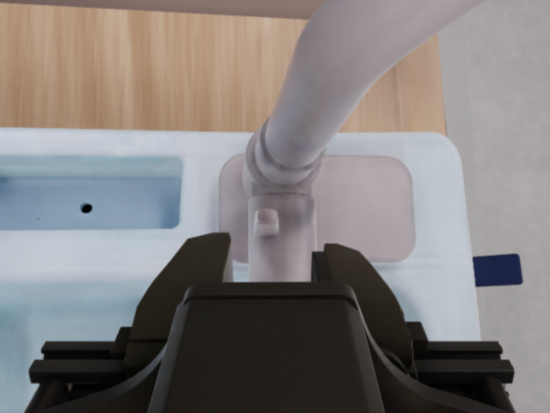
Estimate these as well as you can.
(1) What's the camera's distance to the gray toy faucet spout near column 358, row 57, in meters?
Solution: 0.104 m.
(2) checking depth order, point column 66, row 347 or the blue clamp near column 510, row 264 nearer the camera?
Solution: Point column 66, row 347.
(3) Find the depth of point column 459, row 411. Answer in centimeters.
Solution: 9.3 cm.
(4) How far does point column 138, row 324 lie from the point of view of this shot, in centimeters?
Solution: 11.2 cm.
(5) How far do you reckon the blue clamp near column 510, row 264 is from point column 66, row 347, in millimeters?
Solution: 246 mm.
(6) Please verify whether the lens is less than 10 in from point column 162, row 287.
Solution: Yes.
